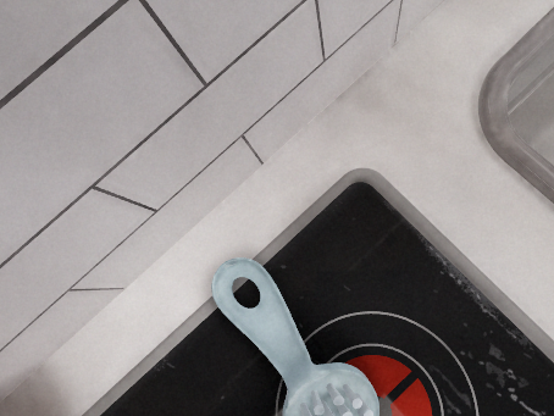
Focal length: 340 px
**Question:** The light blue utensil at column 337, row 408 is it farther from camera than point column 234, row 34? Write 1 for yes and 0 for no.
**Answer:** 1

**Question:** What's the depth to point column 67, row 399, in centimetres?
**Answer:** 18.1cm

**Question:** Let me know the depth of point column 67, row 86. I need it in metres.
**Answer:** 0.089m

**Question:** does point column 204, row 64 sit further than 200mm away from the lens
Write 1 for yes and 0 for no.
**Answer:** 0

